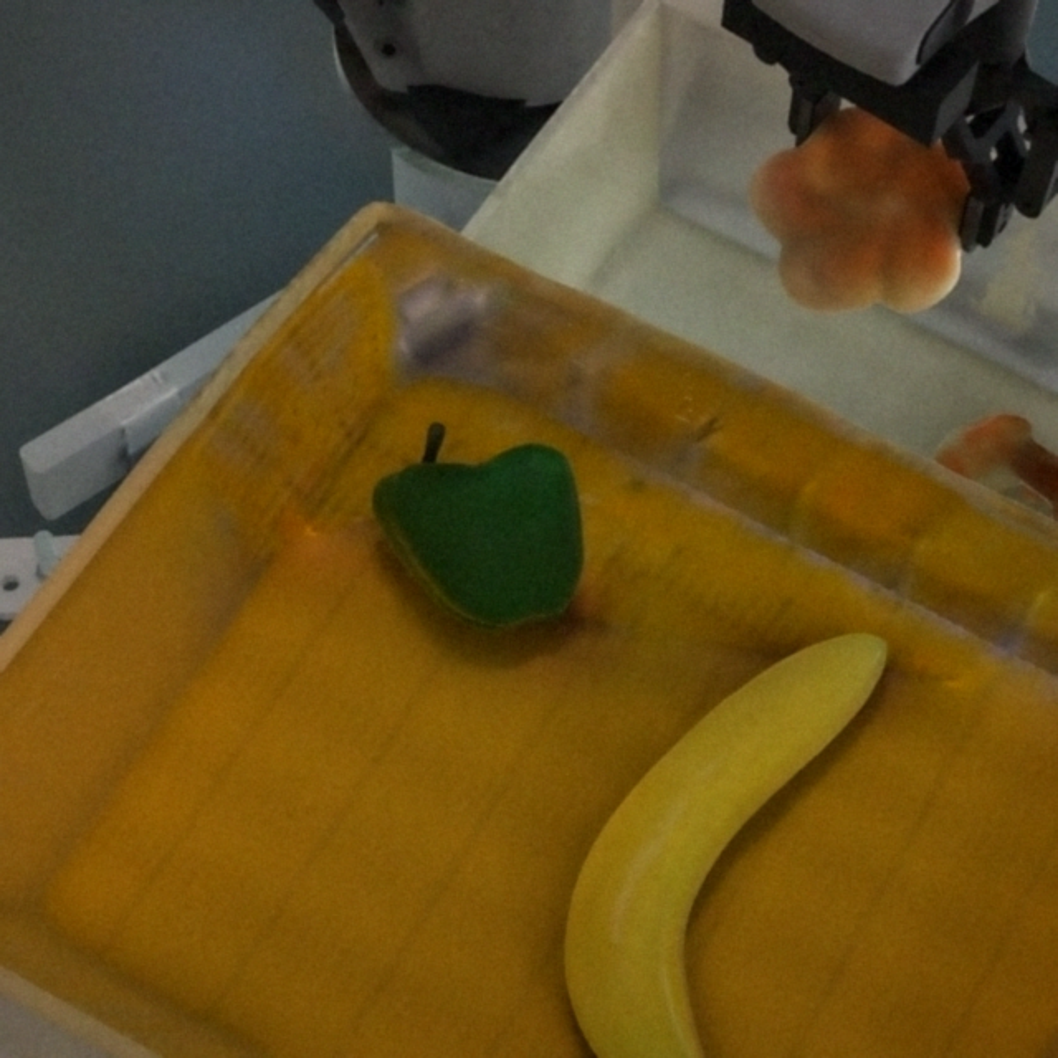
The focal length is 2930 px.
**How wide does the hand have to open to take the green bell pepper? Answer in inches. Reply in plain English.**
The green bell pepper is approximately 3.1in in width.

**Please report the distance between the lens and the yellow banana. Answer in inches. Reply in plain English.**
The range from the camera to the yellow banana is 38.1in.

